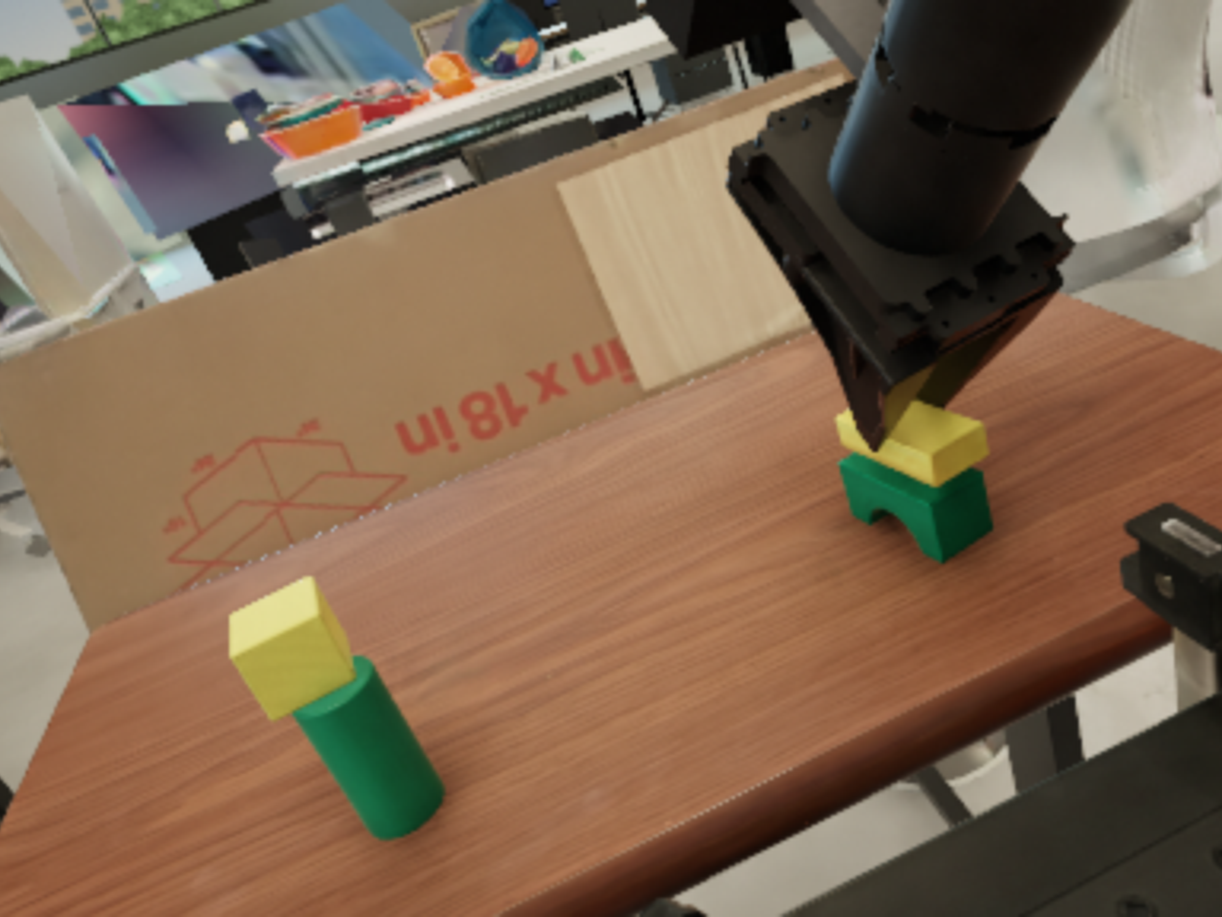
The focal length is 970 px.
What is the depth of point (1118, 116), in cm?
133.3
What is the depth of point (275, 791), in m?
0.386
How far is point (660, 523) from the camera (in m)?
0.482
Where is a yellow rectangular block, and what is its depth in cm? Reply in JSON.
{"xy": [946, 453], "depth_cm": 37.0}
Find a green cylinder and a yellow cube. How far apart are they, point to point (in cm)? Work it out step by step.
Green cylinder: at (393, 803), depth ~ 33.7 cm
Yellow cube: at (284, 625), depth ~ 31.1 cm
Gap across the image ~ 7.1 cm
Depth gap = 33.7 - 31.1 = 2.6 cm
Distance = sqrt(gap across the image**2 + depth gap**2) = sqrt(7.1**2 + 2.6**2) = 7.6 cm
